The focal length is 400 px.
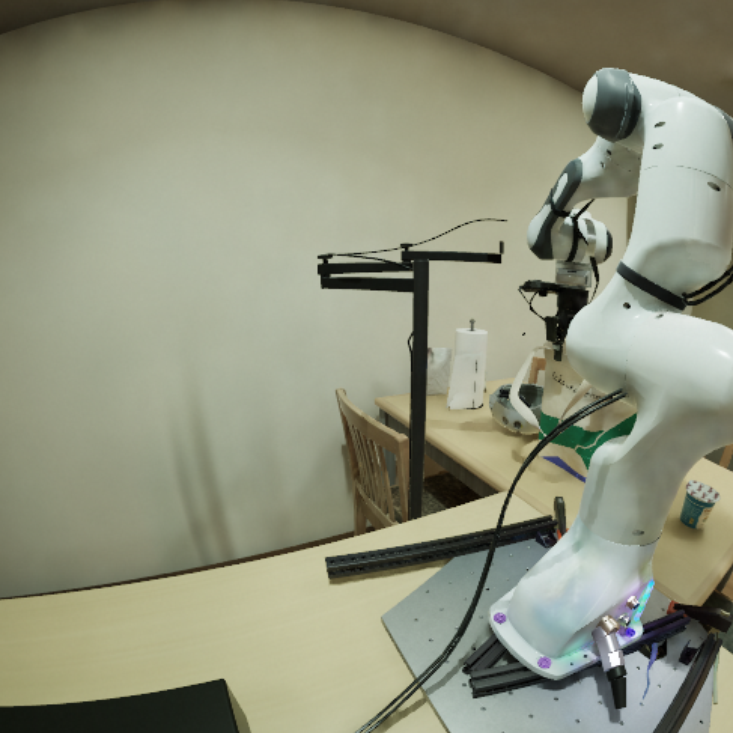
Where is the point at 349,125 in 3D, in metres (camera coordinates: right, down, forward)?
(-0.074, -0.930, 1.365)

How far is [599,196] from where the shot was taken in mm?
560

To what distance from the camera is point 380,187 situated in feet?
4.831

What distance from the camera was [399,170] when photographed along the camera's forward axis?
1.485 meters

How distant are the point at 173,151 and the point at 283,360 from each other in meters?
0.878

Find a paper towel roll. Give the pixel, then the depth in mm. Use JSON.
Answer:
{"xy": [470, 354], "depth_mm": 1400}

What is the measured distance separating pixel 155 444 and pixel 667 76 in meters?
2.831

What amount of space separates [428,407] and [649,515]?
3.806 feet

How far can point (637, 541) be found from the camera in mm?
331

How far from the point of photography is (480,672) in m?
0.338

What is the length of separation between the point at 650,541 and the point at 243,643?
0.523 meters

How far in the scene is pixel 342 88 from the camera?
51.68 inches

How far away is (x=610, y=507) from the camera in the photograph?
34.7 cm

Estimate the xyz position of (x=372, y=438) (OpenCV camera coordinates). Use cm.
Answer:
(1.6, 19.6, 108.2)

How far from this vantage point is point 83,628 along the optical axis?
1.334ft

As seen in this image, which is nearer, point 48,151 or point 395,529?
point 395,529

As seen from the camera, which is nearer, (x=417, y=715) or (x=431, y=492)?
(x=417, y=715)

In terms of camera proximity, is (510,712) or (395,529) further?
(395,529)
